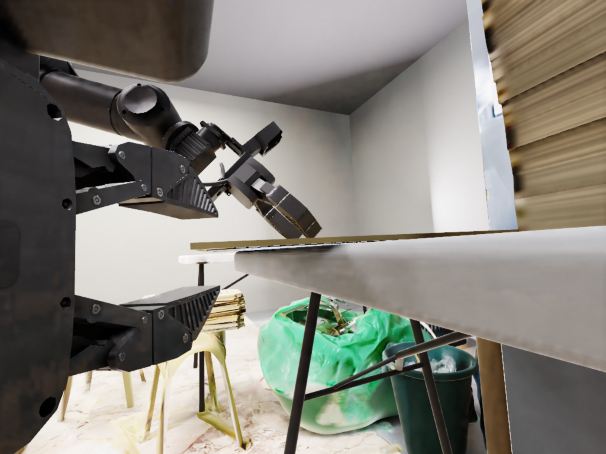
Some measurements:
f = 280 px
Prompt: Which lies at a shorter distance from the camera: the spot at pixel (150, 184) or the pale yellow stool at (208, 343)?
[A] the spot at pixel (150, 184)
[B] the pale yellow stool at (208, 343)
Response: [A]

Prompt: Guess how far the spot at pixel (128, 50) is from the lens.
[A] 4.8 inches
[B] 8.2 inches
[C] 1.6 inches
[D] 2.8 inches
Response: [B]

Prompt: Compute the depth of the spot at pixel (234, 191) in camera coordinates.
[A] 18.1 inches
[B] 64.9 inches
[C] 42.4 inches
[D] 27.7 inches
Response: [A]

Prompt: Give me the depth of the spot at pixel (397, 356).
[A] 23.0 inches
[B] 12.3 inches
Response: [A]

Prompt: Give the depth of the spot at pixel (154, 173) relative to the camera.
[A] 5.2 inches
[B] 10.0 inches
[C] 19.3 inches
Response: [A]

Prompt: The spot at pixel (110, 48) from the pale yellow stool at (208, 343), distance?
[A] 107.1 inches
[B] 66.7 inches
[C] 25.9 inches
[D] 41.5 inches
Response: [D]

Prompt: What's the distance from my viewpoint to the spot at pixel (110, 48)?
[A] 4.0 inches
[B] 8.1 inches
Response: [B]

